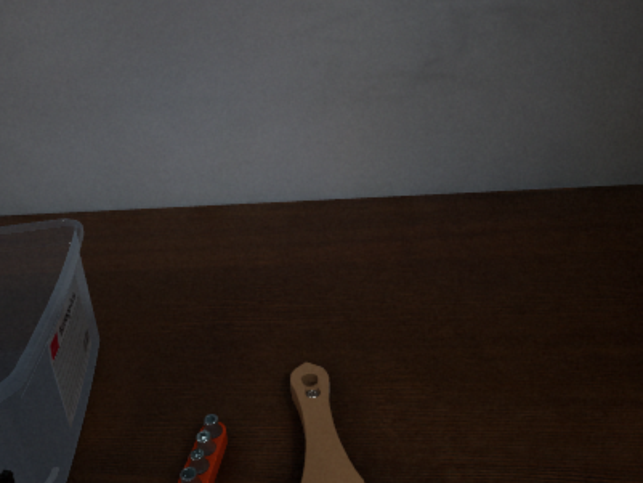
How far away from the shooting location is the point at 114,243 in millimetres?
547

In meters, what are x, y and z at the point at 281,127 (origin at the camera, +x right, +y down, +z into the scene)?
(-0.046, -0.124, 0.582)

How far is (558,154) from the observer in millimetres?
603

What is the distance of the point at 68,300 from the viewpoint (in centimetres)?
30.5

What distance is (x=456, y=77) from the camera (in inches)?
22.13

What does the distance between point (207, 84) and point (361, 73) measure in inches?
6.37

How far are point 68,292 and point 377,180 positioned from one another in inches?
15.29

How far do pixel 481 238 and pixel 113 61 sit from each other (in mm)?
418

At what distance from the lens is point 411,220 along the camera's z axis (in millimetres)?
564

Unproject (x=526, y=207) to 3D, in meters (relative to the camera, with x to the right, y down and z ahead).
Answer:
(0.216, -0.034, 0.579)

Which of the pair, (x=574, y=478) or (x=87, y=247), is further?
(x=87, y=247)

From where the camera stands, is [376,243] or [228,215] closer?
[376,243]

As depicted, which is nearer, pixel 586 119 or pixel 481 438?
pixel 481 438

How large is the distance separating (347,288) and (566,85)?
32.3 cm

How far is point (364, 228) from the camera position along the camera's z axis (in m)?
0.552

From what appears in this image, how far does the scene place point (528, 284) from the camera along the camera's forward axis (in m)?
0.449

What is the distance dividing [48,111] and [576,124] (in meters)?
0.572

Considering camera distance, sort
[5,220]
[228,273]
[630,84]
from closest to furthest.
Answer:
[228,273] < [630,84] < [5,220]

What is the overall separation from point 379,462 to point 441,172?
0.390 meters

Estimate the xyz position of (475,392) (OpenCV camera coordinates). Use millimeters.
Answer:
(99, 98, 340)

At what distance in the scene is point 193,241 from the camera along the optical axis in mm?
543

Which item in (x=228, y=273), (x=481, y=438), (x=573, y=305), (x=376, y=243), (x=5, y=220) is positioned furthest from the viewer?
(x=5, y=220)

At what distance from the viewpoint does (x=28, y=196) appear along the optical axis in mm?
614
